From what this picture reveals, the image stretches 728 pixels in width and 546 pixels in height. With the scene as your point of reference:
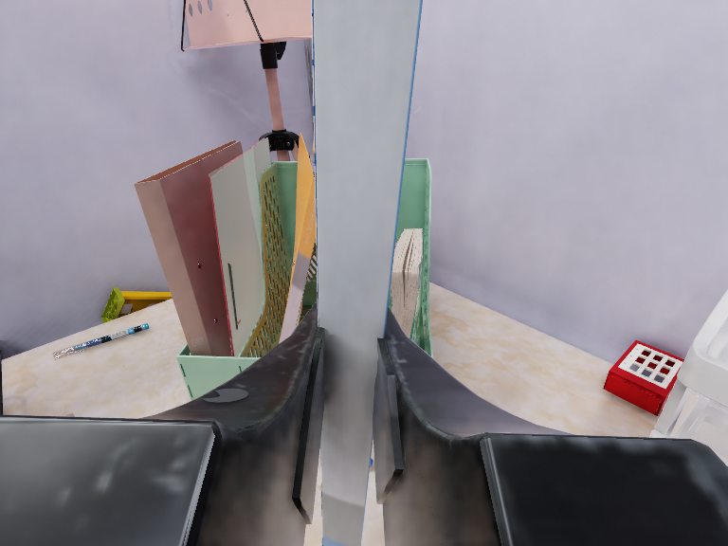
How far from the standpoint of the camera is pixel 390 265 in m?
0.093

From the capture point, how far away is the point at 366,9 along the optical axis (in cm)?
6.6

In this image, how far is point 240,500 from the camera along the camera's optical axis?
3.9 cm

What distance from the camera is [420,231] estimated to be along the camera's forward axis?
52.0 centimetres

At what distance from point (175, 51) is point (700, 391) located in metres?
0.883

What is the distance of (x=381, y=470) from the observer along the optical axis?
0.325 ft

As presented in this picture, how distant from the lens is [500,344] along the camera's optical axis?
0.622m

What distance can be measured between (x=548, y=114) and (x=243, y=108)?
604mm

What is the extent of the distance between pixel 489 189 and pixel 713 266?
1.072 feet

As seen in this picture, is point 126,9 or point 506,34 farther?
point 126,9

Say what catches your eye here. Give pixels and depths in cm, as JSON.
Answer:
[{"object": "red box", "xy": [626, 381], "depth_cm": 50.0}]

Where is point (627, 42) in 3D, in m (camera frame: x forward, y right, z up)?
(0.472, 0.322, 0.283)

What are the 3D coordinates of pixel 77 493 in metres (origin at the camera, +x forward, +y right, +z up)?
(0.029, -0.022, -0.017)

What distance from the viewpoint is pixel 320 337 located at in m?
0.105

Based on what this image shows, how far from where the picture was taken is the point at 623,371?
51.2 cm

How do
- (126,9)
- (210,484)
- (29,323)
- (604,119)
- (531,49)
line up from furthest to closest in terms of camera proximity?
(29,323)
(126,9)
(531,49)
(604,119)
(210,484)

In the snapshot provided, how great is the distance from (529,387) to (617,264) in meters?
0.223

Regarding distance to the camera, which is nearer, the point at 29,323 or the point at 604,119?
the point at 604,119
